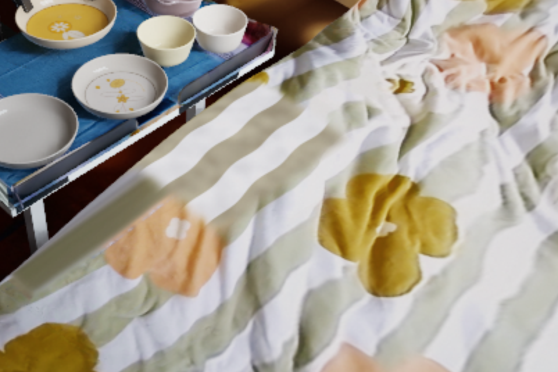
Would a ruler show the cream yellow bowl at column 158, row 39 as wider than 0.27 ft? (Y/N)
Y.

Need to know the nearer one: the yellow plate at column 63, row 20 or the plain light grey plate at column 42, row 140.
The plain light grey plate.

